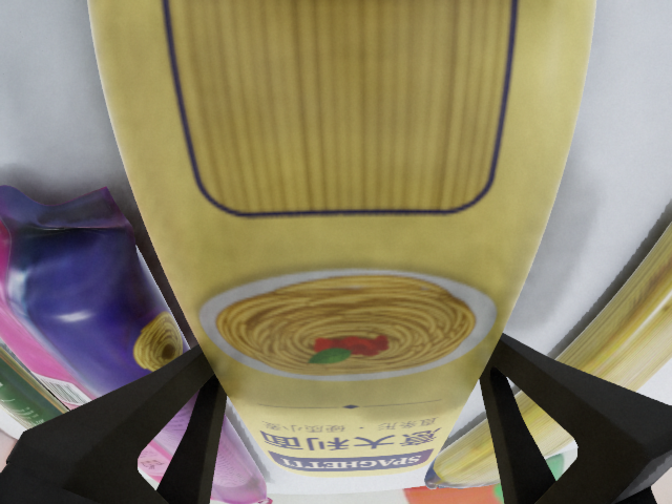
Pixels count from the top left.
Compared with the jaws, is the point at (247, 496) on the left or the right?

Left

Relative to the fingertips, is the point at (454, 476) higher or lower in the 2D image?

Lower

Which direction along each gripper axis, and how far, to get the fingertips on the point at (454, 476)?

67 mm right, 124 mm down, 7 mm forward

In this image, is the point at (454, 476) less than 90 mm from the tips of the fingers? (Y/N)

N

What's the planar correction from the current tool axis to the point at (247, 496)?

72 mm left, 177 mm down

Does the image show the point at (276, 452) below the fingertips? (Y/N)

Y

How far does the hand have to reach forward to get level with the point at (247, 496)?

15 mm

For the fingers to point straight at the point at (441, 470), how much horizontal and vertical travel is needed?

61 mm right, 127 mm down

